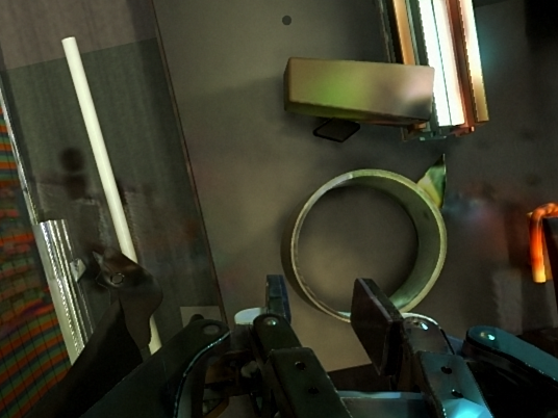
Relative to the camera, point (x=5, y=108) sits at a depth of 991 mm.
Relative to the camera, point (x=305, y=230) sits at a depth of 236 mm.
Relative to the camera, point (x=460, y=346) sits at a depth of 127 mm.
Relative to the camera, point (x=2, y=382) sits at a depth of 656 mm.
